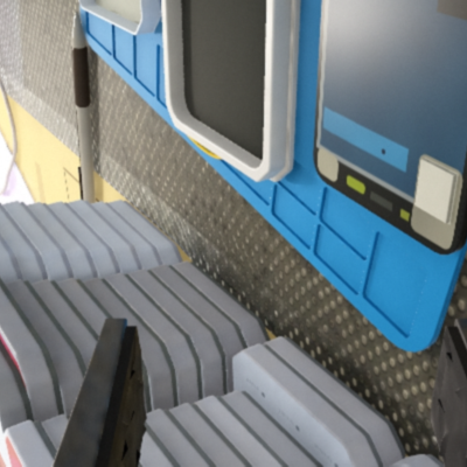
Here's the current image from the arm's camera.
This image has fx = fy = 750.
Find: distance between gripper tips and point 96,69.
That's about 14.3 inches.
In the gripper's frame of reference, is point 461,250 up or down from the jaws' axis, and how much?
Go 0.9 inches down.
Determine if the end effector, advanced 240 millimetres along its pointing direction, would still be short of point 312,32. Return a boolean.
False
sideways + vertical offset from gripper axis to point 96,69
Shift 4.0 inches left and 2.0 inches down.
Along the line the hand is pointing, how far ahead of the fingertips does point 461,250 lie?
3.3 inches forward.
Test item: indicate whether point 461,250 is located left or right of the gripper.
Going by the photo, right.
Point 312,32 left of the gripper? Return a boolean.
False
